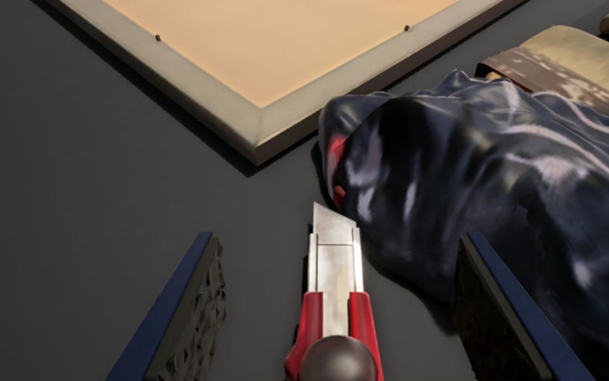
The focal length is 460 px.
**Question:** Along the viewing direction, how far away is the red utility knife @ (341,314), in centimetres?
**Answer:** 15.5 centimetres.

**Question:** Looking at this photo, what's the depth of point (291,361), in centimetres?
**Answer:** 13.9 centimetres.

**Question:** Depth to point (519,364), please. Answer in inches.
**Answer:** 3.3 inches.

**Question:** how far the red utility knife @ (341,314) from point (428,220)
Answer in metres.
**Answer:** 0.046 metres.

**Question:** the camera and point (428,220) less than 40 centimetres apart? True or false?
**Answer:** True.

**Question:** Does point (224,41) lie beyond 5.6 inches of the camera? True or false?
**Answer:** True.

